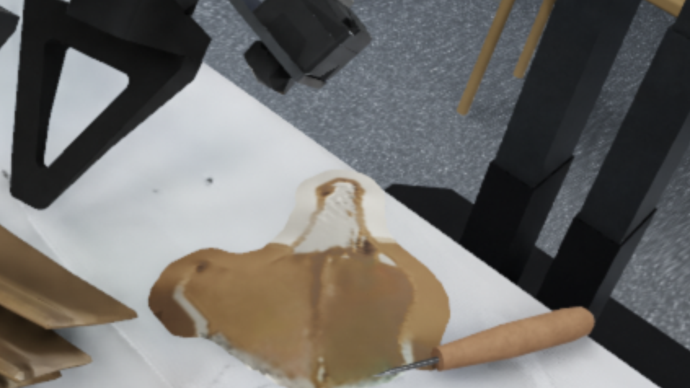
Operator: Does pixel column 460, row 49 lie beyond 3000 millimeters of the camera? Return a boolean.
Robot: false
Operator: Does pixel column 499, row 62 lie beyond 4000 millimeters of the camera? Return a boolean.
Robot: false
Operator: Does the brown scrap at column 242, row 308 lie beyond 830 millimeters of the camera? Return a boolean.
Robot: false
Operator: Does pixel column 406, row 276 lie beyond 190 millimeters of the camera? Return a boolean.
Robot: true
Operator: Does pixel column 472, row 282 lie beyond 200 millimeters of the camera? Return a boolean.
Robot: true
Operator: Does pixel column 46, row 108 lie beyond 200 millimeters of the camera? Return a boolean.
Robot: true
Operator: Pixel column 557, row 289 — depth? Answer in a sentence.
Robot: I'd say 951 millimeters.
